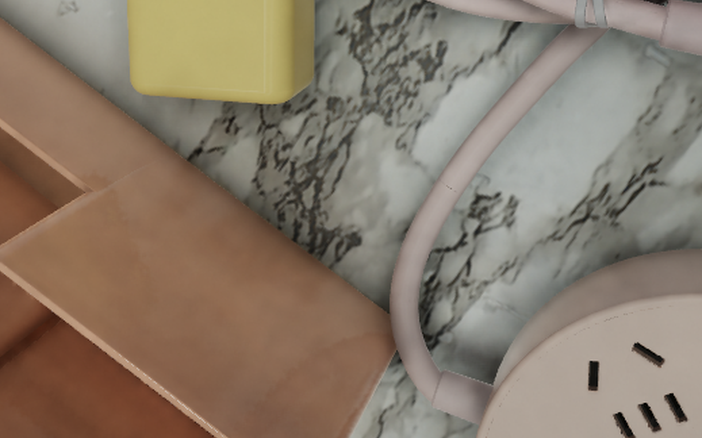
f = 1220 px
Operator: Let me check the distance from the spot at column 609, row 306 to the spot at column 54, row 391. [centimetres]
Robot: About 14.5 centimetres
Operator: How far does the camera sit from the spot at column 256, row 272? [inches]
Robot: About 11.8 inches
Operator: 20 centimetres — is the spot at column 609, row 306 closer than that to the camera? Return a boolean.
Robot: False
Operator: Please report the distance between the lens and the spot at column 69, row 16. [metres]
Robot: About 0.320 metres
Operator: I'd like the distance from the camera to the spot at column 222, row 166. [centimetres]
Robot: About 32.2 centimetres
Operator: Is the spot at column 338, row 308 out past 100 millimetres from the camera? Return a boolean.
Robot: True
